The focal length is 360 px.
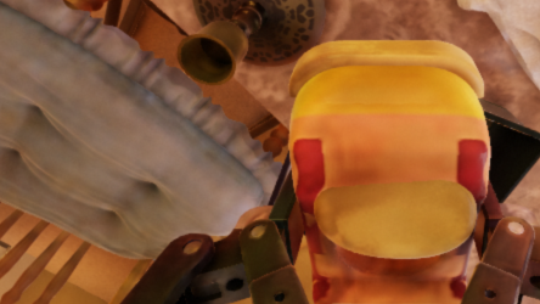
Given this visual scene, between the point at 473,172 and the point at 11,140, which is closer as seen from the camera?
the point at 473,172

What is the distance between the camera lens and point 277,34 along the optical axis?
25.8 centimetres

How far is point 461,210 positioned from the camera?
0.365 feet

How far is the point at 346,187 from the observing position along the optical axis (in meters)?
0.124

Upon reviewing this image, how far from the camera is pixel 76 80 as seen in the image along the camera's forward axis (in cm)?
48.4

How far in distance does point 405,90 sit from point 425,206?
0.128ft

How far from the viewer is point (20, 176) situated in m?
0.658

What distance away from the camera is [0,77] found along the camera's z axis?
1.665ft

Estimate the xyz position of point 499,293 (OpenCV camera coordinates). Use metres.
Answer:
(0.057, 0.035, 0.084)

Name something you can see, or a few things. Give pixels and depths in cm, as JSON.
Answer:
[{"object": "ruffled seat cushion", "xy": [52, 94], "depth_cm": 50.3}]

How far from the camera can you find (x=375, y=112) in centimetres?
11.5

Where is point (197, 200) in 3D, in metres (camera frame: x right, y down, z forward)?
(-0.075, 0.054, 0.558)

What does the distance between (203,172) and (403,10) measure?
1.151 ft

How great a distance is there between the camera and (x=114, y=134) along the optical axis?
0.516 meters

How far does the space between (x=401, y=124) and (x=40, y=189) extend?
2.111 feet
